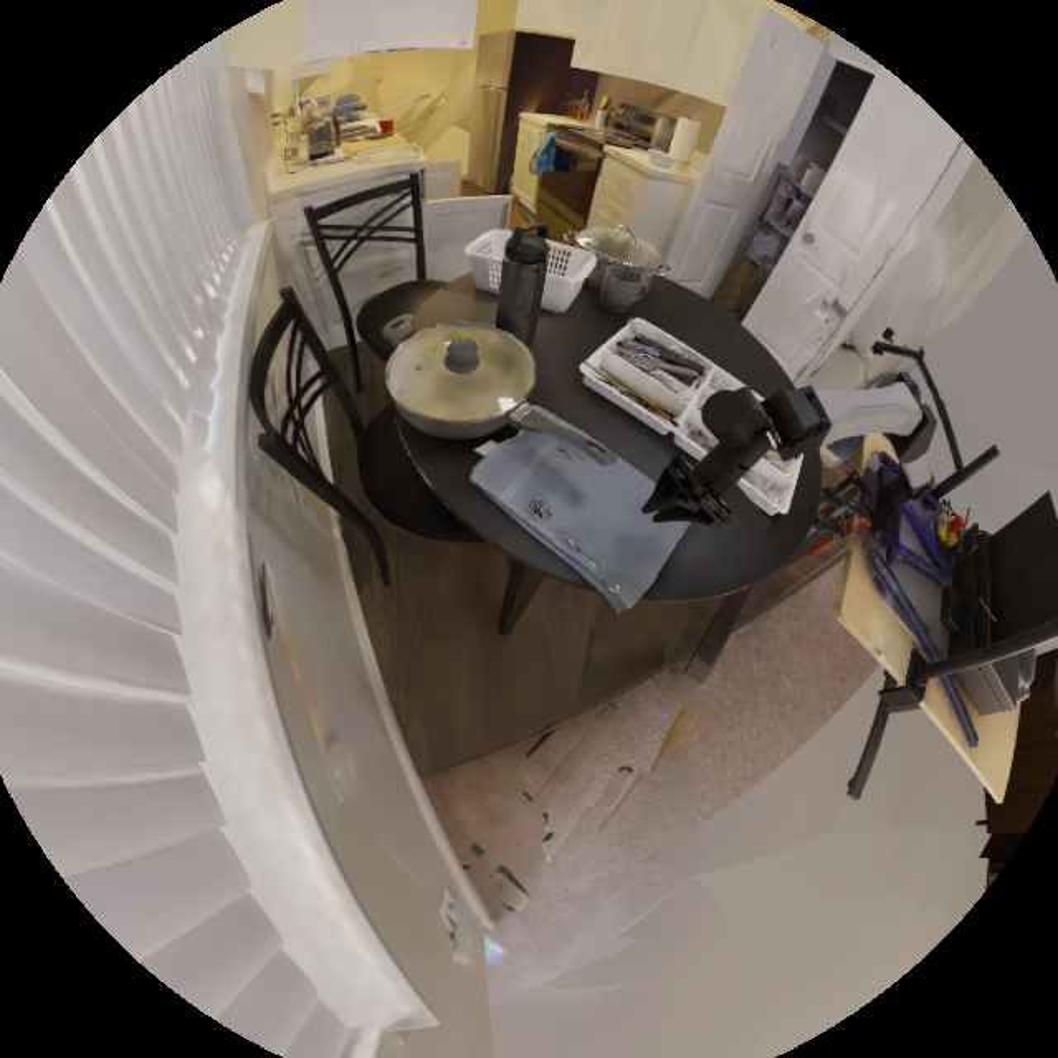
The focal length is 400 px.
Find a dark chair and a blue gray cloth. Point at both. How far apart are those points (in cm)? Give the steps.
Dark chair: pixel (417, 516), depth ≈ 93.8 cm
Blue gray cloth: pixel (617, 529), depth ≈ 63.7 cm
Offset in the image plane ≈ 41.1 cm
Depth offset = 93.8 - 63.7 = 30.1 cm
Straight-line distance = √(offset in the image plane² + depth offset²) = √(41.1² + 30.1²) = 50.9 cm
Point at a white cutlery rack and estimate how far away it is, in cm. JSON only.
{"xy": [642, 382], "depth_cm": 77.8}
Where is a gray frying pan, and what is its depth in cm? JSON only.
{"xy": [460, 432], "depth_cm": 64.4}
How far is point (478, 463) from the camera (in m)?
0.660
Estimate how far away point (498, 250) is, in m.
0.914
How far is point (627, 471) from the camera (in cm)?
68.6
